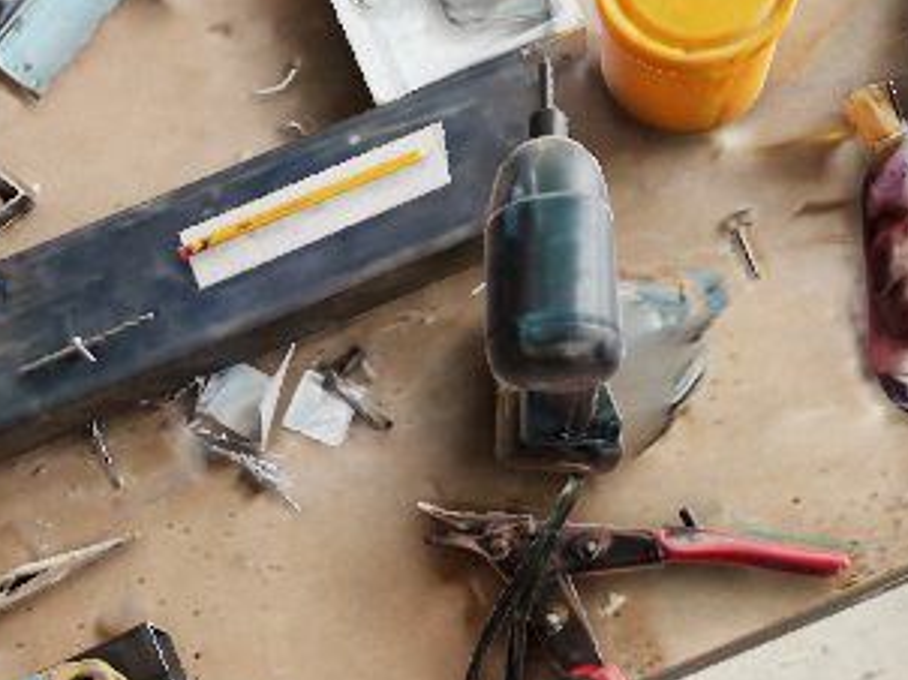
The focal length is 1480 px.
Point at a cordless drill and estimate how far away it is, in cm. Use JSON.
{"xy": [566, 320], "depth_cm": 66.6}
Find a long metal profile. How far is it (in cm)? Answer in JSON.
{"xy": [157, 672], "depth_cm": 84.3}
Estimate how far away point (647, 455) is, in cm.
90.8
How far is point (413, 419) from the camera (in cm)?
92.1
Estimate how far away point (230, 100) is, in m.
0.98
